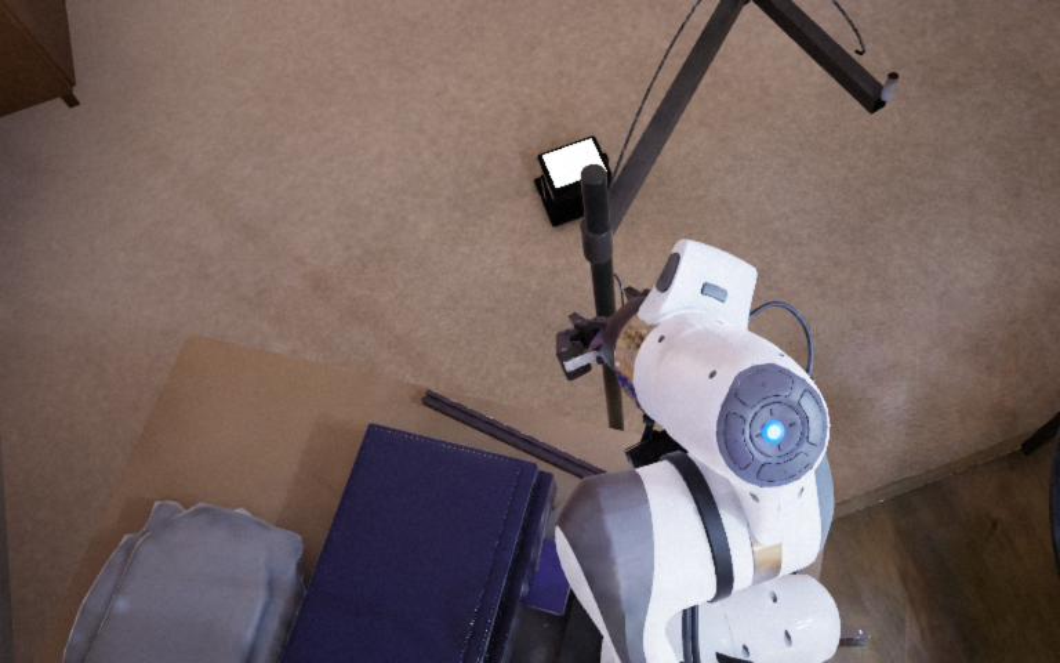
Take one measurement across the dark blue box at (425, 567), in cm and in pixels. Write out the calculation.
Real size ≈ 29.2 cm
Edge pixels: (325, 540), (507, 589)
Size in the image = √((507 − 325)² + (589 − 540)²) = 188 px
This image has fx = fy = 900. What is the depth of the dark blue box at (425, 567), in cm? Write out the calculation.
Depth = focal length × real size ÷ size in the image = 900 × 29.2 ÷ 188 = 139.8 cm
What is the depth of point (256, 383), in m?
1.67
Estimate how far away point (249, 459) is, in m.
1.61
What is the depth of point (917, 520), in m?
2.19
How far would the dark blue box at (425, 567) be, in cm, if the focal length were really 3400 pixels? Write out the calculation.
Depth = focal length × real size ÷ size in the image = 3400 × 29.2 ÷ 188 = 528.1 cm
